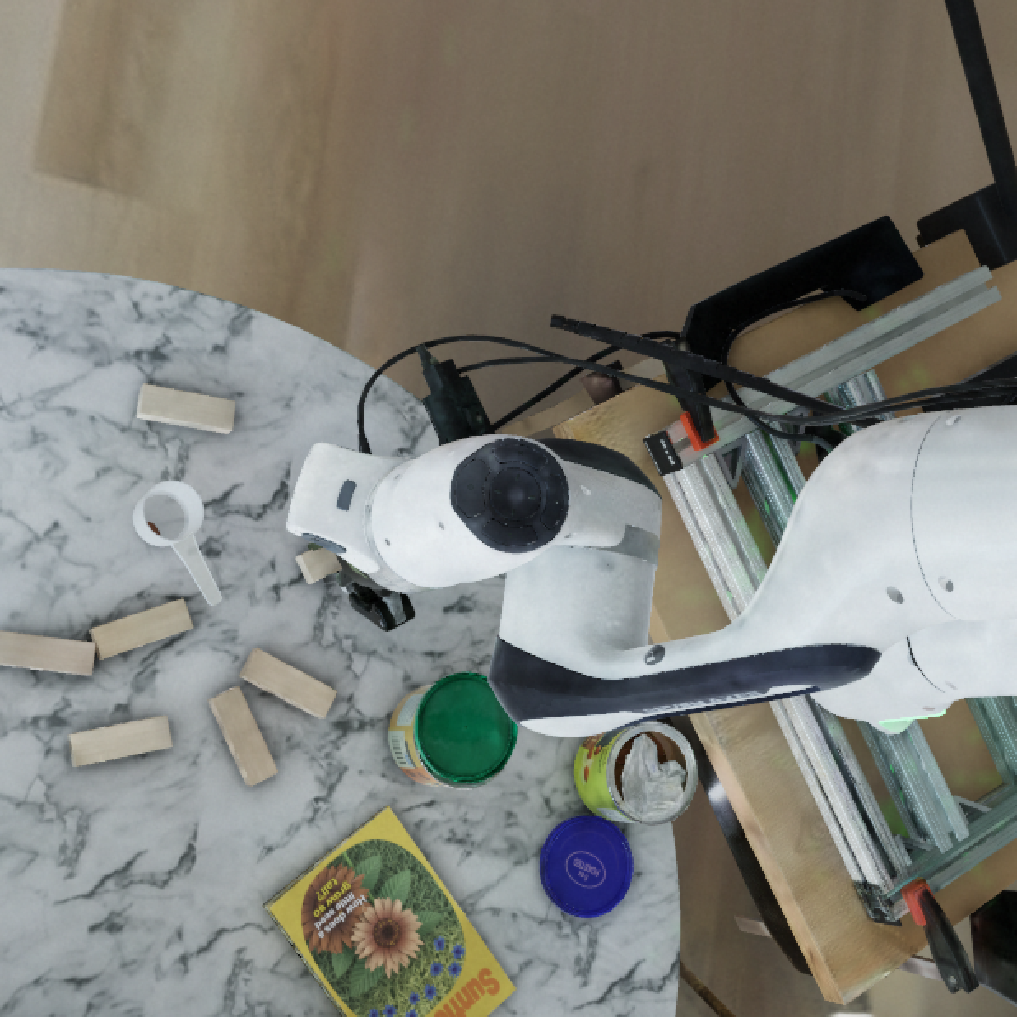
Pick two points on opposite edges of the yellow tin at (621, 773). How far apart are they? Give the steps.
Real span ≈ 10.2 cm
Edges: (574, 773), (697, 773)
Apparent span = 697 − 574 = 123 px
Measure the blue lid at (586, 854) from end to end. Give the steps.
Real span ≈ 8.6 cm
Edges: (586, 814), (586, 917)
Apparent span = 917 − 814 = 103 px
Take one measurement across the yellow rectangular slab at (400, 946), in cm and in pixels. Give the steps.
Real span ≈ 13.1 cm
Edges: (329, 997), (458, 905)
Apparent span = √((458 − 329)² + (997 − 905)²) = 158 px
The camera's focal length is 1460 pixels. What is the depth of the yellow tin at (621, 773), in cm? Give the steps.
Depth = focal length × real span / apparent span = 1460 × 10.2 / 123 = 121.1 cm
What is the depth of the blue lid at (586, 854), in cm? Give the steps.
Depth = focal length × real span / apparent span = 1460 × 8.6 / 103 = 121.9 cm
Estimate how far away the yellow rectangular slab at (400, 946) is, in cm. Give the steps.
Depth = focal length × real span / apparent span = 1460 × 13.1 / 158 = 121.1 cm
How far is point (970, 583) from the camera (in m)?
0.715
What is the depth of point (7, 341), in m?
1.127
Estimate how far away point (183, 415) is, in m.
1.152
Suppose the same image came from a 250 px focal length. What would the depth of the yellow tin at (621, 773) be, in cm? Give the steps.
Depth = focal length × real span / apparent span = 250 × 10.2 / 123 = 20.7 cm
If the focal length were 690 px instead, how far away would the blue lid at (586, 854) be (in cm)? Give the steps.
Depth = focal length × real span / apparent span = 690 × 8.6 / 103 = 57.6 cm
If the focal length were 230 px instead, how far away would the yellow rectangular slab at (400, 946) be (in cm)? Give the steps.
Depth = focal length × real span / apparent span = 230 × 13.1 / 158 = 19.1 cm
